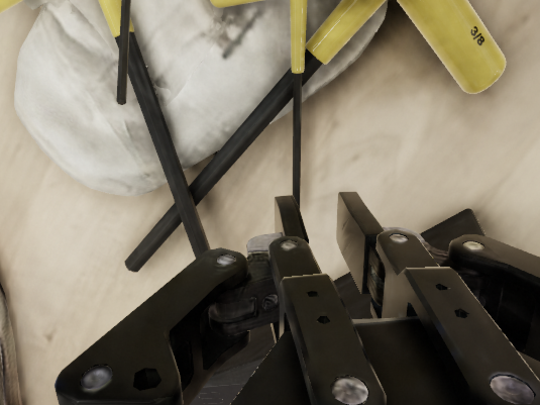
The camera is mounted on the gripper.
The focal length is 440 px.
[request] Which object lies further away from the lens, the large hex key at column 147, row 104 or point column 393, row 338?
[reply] large hex key at column 147, row 104
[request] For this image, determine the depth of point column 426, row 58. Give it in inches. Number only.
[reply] 8.3
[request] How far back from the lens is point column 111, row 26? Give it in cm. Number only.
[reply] 19.1
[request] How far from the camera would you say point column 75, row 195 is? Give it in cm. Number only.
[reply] 25.0
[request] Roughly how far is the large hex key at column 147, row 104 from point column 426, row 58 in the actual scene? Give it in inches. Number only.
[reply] 5.1
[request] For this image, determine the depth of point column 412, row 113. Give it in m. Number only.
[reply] 0.218
